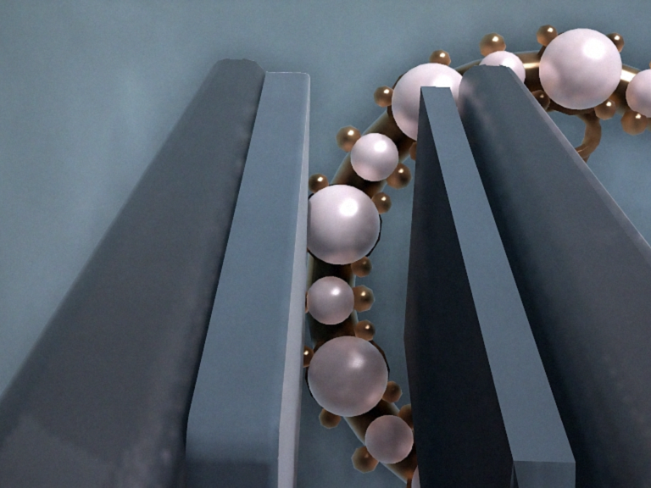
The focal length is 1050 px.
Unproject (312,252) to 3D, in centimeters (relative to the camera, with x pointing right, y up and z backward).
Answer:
(-0.1, -0.1, -7.6)

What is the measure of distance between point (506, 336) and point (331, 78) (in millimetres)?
61

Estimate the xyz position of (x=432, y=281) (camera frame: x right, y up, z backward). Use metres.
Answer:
(0.006, -0.002, -0.060)

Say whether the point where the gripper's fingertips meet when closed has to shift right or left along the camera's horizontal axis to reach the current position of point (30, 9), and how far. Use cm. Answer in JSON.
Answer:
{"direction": "left", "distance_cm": 3.0}

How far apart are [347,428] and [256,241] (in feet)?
0.182

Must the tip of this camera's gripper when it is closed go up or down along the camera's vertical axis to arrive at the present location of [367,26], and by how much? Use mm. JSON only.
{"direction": "up", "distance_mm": 18}

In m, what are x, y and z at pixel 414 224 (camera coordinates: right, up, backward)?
(0.006, 0.001, -0.074)

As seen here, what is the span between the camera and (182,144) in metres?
0.056

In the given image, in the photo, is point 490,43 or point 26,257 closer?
point 490,43

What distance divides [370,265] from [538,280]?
0.110ft

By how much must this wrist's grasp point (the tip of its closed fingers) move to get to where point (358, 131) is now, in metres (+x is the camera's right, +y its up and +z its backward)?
(0.000, 0.006, -0.002)

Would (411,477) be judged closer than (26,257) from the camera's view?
Yes

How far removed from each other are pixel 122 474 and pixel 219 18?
0.074m

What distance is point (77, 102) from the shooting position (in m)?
0.099

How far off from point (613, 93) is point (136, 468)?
0.058 m

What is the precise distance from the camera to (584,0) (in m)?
0.098

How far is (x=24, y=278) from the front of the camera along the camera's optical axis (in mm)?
99

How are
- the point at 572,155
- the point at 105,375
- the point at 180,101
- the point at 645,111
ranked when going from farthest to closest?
the point at 180,101 > the point at 645,111 > the point at 572,155 > the point at 105,375

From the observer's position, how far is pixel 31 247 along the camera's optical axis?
99 millimetres

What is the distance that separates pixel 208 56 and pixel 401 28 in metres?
0.018

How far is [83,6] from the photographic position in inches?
3.88

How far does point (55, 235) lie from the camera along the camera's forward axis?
0.099 meters

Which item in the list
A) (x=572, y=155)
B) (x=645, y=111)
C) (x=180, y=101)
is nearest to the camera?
(x=572, y=155)

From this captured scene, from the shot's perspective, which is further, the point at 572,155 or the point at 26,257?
the point at 26,257

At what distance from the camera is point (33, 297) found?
9.9 cm

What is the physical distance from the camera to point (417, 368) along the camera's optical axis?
2.69 inches

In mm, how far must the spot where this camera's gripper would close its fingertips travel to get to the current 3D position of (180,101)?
29
